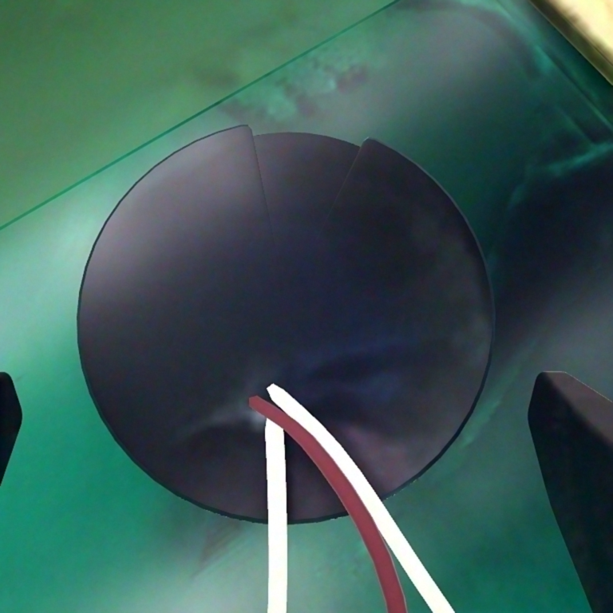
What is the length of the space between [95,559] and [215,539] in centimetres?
3.8

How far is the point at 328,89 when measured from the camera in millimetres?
233

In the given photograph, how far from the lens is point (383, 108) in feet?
0.76

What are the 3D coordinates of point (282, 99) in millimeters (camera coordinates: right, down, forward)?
(-10, -81, 232)

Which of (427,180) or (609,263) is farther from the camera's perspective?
(609,263)

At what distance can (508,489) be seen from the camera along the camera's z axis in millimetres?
193

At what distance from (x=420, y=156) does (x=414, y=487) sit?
12.1 cm

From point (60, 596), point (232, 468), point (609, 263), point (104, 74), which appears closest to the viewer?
point (232, 468)

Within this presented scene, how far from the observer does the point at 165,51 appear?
0.857 feet

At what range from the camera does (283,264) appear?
0.354ft

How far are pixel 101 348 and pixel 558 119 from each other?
0.20 metres

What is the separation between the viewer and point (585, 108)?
0.759ft

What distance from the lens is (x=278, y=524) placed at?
0.09m

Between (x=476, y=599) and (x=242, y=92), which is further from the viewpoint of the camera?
(x=242, y=92)

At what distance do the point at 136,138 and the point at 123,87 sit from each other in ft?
0.09

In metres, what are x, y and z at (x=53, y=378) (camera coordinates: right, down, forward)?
(-0.087, 0.025, 0.202)

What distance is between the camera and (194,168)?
4.46 inches
